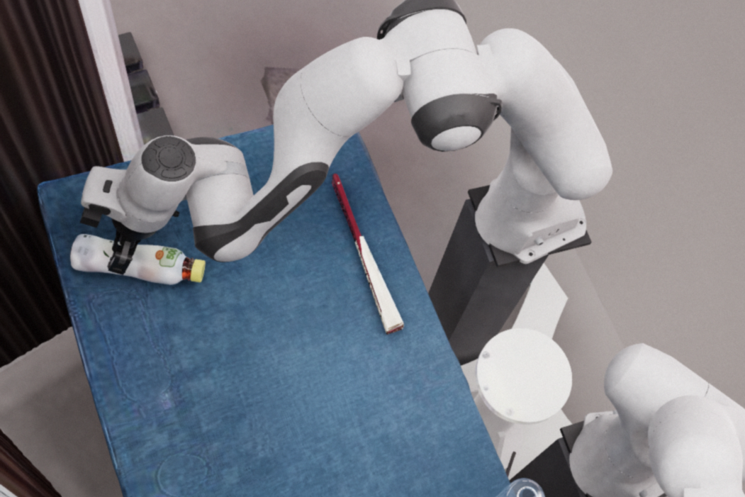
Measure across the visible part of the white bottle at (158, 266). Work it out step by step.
Physical size ≈ 6.5 cm
Opposite edges: (156, 282), (163, 246)
Size in pixels = sqrt((163 - 156)^2 + (282 - 246)^2) = 37 px
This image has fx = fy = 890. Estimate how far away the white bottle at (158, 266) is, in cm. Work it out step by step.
Depth = focal length * physical size / size in pixels = 890 * 6.5 / 37 = 156.4 cm
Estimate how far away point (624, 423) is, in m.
1.318
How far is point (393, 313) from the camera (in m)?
1.600
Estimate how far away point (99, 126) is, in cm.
162.4
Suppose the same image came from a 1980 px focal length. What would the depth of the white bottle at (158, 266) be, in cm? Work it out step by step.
Depth = focal length * physical size / size in pixels = 1980 * 6.5 / 37 = 347.8 cm
